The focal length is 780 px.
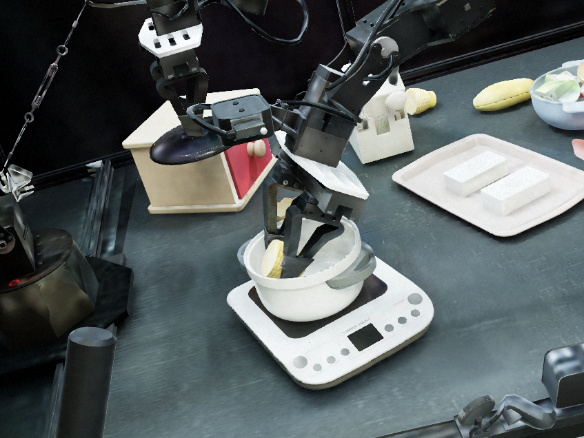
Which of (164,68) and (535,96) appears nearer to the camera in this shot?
(164,68)

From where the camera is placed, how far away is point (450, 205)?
0.915m

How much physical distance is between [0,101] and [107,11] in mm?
226

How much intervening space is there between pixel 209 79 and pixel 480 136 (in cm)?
45.0

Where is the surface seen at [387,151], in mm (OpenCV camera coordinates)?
(128, -91, 1050)

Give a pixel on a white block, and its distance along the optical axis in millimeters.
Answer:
(518, 187), 871 millimeters

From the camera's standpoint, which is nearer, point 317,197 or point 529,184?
point 317,197

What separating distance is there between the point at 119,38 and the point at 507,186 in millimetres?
642

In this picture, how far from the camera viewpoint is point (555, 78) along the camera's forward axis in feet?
3.355

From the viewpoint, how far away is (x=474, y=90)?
1.185 meters

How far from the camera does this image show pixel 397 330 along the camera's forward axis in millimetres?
710

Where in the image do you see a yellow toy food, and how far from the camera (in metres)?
[422,98], 1.138 metres

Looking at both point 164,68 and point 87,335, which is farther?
point 164,68

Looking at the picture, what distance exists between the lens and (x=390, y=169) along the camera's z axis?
103.4 centimetres

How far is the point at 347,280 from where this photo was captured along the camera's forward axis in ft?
2.312

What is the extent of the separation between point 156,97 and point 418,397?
2.451 feet

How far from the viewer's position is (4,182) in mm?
1254

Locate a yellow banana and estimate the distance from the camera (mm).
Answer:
(505, 91), 1082 mm

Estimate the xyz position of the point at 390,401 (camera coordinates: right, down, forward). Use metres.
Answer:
(0.085, 0.158, 0.671)

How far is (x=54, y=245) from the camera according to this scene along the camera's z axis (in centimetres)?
86.1
